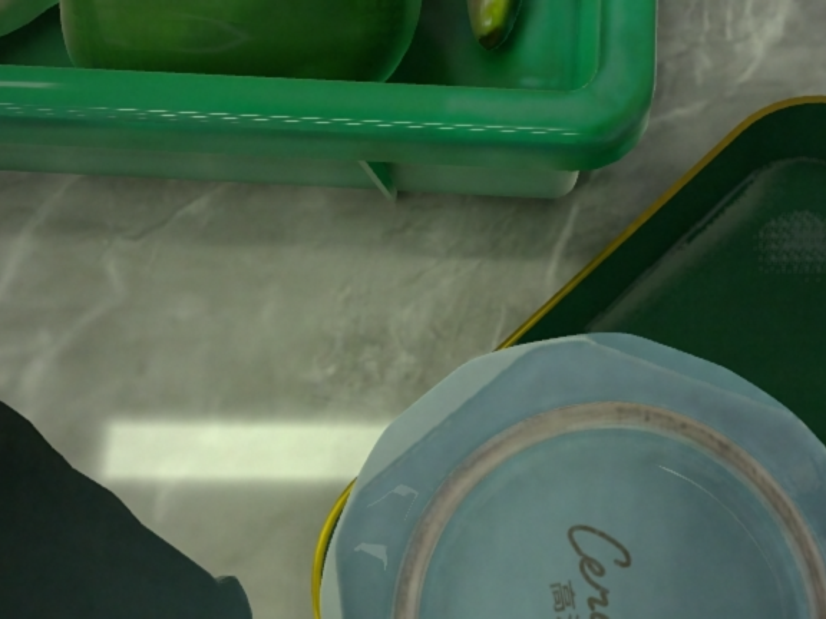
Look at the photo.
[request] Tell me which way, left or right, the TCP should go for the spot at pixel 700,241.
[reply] The spot at pixel 700,241? right.
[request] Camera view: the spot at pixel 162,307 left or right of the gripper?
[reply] It's left for the spot at pixel 162,307.
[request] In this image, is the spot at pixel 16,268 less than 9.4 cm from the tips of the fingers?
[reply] No.
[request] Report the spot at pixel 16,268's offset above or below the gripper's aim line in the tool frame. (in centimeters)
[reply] It's 2.0 cm up.
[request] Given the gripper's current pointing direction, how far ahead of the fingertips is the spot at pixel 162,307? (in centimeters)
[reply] 12.7 cm or so.
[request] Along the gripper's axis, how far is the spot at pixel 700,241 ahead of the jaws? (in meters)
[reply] I'd say 0.128 m.
